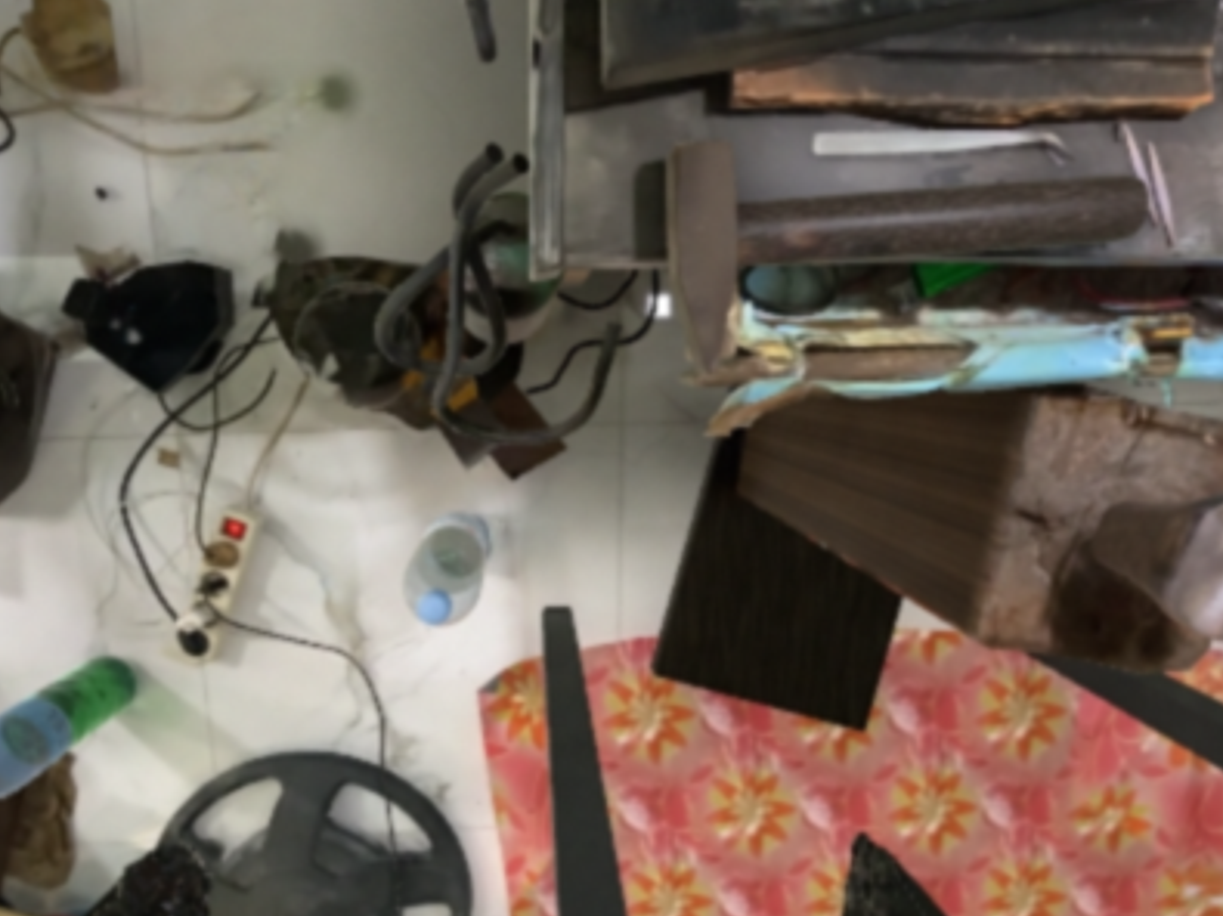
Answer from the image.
Prompt: I need the width of the black angular box at (147, 314).
Response: 18.3 centimetres.

Prompt: Tell me which of the hammer at (1085, 208) and the dark hose at (512, 168) is more distant from the lens.
Response: The dark hose.

Prompt: Straight-line distance, the black angular box at (147, 314) to the tweezers at (849, 143)?
Response: 88.2 centimetres.

Prompt: If you measured straight from the dark hose at (512, 168) to the hammer at (1085, 208) with a ruler, what would you get?
Response: 27.2 centimetres.

Prompt: Tell me which of the black angular box at (147, 314) and the tweezers at (849, 143) sits nearer to the lens.
Response: The tweezers.

